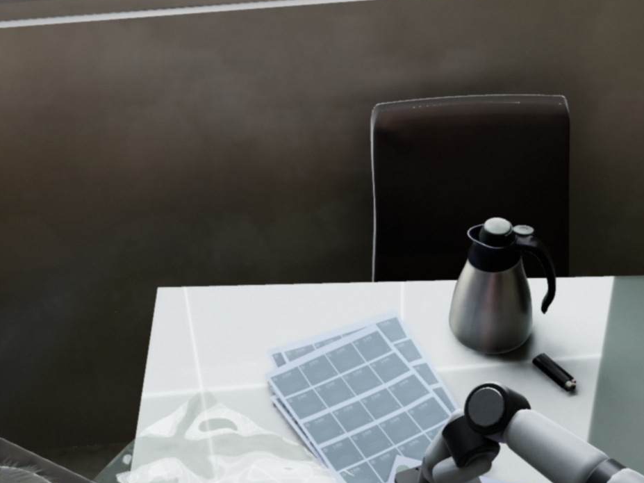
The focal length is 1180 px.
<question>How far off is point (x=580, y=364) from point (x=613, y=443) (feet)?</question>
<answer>The segment joining point (x=613, y=443) and point (x=580, y=364) has a length of 0.5 feet.</answer>
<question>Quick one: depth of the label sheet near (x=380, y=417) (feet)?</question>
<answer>In camera coordinates, the label sheet near (x=380, y=417) has a depth of 5.8 feet.</answer>
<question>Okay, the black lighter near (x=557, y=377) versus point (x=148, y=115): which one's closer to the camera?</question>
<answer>Out of the black lighter near (x=557, y=377) and point (x=148, y=115), closest to the camera is the black lighter near (x=557, y=377).</answer>
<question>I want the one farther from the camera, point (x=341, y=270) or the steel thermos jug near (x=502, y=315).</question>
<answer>Between point (x=341, y=270) and the steel thermos jug near (x=502, y=315), the one lying at greater depth is point (x=341, y=270).</answer>
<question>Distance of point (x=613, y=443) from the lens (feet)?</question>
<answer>Point (x=613, y=443) sits 5.6 feet from the camera.</answer>
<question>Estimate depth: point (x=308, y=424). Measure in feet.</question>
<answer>The estimated depth of point (x=308, y=424) from the camera is 5.8 feet.</answer>
